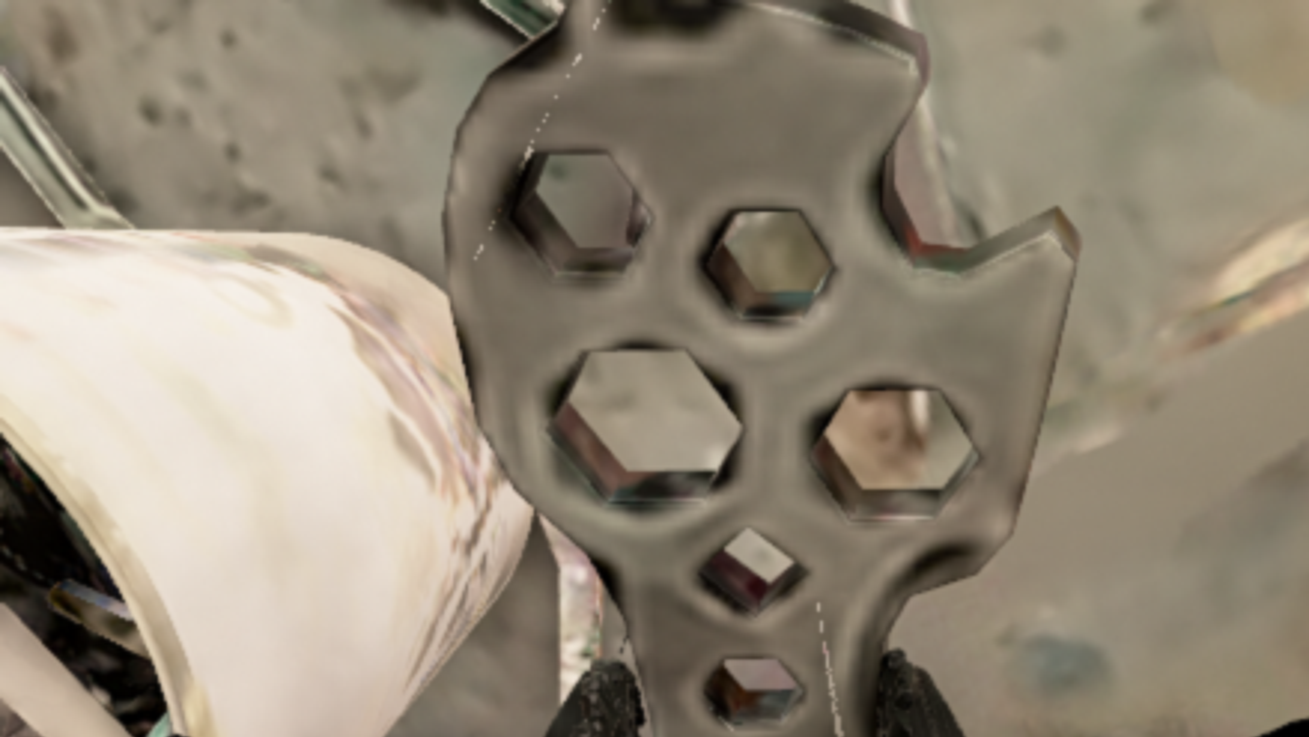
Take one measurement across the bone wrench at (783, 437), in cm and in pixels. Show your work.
Real size: about 4.8 cm
Endpoints: (483, 437), (1036, 437)
Size in pixels = 1036 - 483 = 553 px
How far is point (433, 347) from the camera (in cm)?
23.0
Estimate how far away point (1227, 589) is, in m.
0.269
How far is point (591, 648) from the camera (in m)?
0.278
